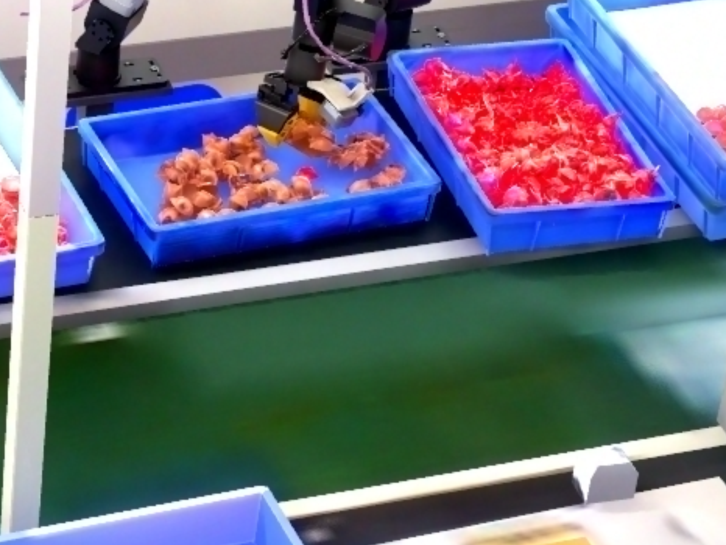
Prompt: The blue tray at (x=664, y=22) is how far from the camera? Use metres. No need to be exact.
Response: Approx. 4.8 meters

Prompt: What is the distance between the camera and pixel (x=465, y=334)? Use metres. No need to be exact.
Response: Approx. 4.3 meters

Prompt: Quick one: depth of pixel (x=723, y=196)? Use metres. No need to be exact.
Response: Approx. 4.4 meters

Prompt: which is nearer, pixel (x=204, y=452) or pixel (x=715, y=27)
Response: Pixel (x=204, y=452)

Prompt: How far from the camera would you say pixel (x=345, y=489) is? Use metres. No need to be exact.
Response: Approx. 4.0 meters

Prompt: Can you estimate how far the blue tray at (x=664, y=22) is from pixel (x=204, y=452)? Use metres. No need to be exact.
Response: Approx. 1.2 meters

